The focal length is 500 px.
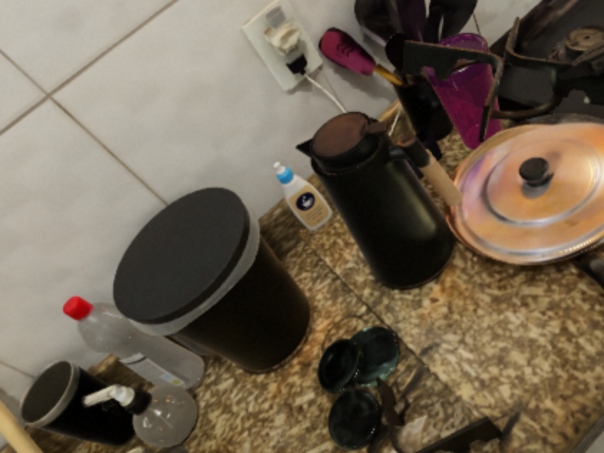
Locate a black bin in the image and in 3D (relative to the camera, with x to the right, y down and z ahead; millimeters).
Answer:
[168, 248], at (-179, 29, 713)

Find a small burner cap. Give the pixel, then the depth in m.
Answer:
(353,432), 0.674 m

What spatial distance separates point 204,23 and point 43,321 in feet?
1.671

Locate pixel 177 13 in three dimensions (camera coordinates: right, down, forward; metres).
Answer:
(-0.169, -0.292, 0.689)

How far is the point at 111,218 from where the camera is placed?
0.790 metres

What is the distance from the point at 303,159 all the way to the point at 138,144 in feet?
0.918

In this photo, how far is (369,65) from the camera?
2.653 ft

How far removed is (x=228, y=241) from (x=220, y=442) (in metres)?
0.325

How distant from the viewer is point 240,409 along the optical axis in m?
0.800

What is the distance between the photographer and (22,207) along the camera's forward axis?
2.380 ft

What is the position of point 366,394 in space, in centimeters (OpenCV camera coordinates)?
(8.9, 22.7, 69.3)

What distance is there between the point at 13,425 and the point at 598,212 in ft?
2.839

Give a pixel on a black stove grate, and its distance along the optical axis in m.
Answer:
(419, 58), 0.563 m

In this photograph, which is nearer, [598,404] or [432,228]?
[598,404]

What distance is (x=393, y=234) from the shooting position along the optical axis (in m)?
0.663

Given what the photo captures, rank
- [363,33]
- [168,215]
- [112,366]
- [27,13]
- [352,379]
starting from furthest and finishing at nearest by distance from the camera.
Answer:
[112,366], [363,33], [168,215], [352,379], [27,13]

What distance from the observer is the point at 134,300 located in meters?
0.681

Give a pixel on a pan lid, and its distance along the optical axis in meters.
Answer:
[564, 161], 0.657 meters

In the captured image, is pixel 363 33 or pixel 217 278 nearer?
pixel 217 278

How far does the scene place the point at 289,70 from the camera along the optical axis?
793 millimetres

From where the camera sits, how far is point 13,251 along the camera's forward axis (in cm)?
75.0

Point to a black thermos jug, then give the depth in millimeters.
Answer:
(372, 204), 626 millimeters
